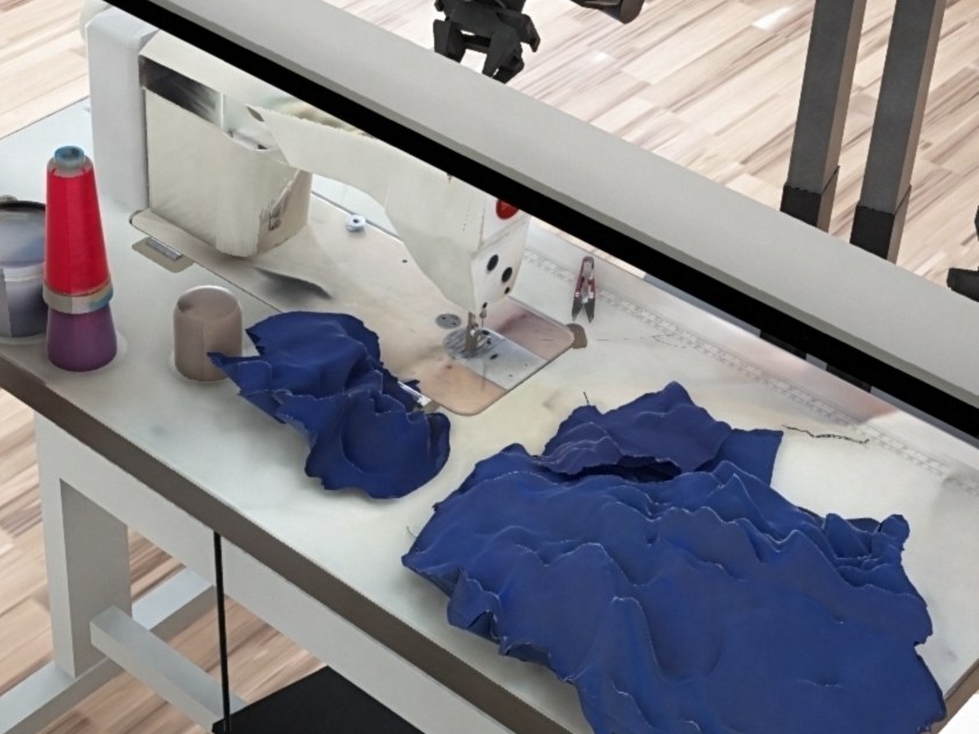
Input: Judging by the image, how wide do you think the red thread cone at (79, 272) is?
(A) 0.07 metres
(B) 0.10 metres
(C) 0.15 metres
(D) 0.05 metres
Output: (D) 0.05 metres
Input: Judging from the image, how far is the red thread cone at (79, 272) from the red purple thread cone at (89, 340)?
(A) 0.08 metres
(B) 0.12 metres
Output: (A) 0.08 metres
